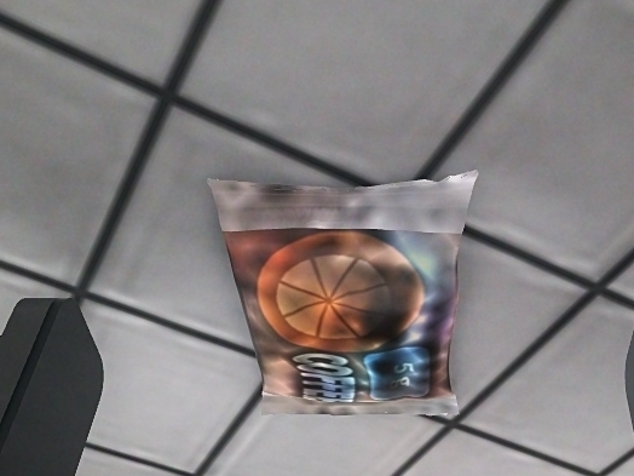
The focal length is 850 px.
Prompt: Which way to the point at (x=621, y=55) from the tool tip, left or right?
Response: Right

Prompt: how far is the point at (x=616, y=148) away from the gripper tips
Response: Approximately 4.7 centimetres

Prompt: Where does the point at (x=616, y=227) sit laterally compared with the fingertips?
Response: Right: 4.1 centimetres

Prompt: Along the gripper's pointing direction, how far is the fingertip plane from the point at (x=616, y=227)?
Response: Approximately 0.8 centimetres

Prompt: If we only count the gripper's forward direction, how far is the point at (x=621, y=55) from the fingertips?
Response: Approximately 0.9 centimetres

